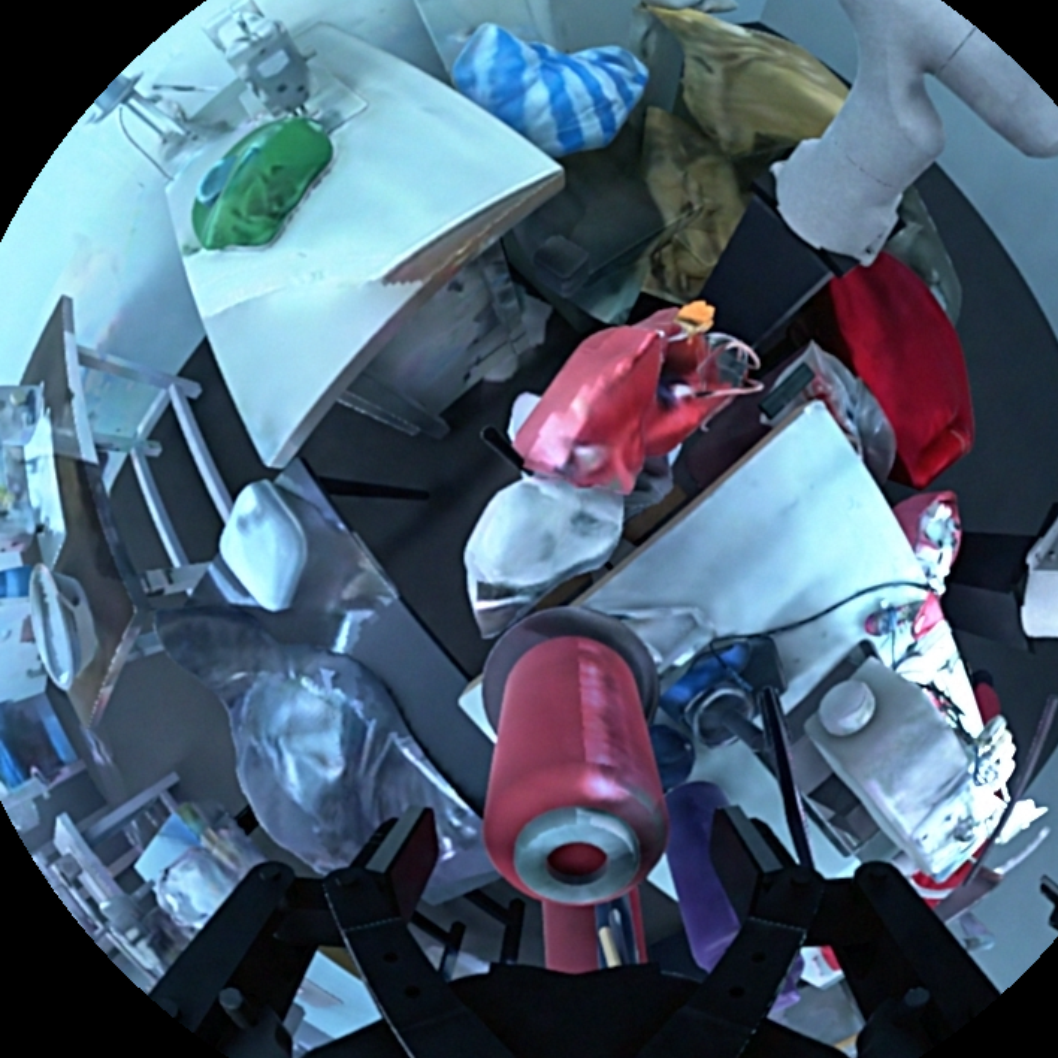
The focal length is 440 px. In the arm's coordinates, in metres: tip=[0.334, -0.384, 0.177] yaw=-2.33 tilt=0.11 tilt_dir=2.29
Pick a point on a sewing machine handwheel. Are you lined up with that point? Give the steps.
Sewing machine handwheel: at (837, 709)
Going straight down, the gripper lands at: (576, 668)
Offset right in the image ~ 0.268 m
Offset up in the image ~ -0.102 m
Image right, in the arm's axes = (cos(yaw), sin(yaw)) = (cos(-2.33), sin(-2.33)) = (-0.688, -0.725)
Image up, in the arm's axes = (-sin(yaw), cos(yaw)) = (0.725, -0.688)
Move = offset right * image right + offset up * image up = 0.268 * (-0.688, -0.725) + (-0.102) * (0.725, -0.688) = (-0.258, -0.124) m
Target = tip + move = (0.334, -0.384) + (-0.258, -0.124) = (0.076, -0.508) m
Length of the move = sqrt((-0.258)**2 + (-0.124)**2) = 0.286 m
Lined up (within 0.02 m)? 0.286 >= 0.02, so no
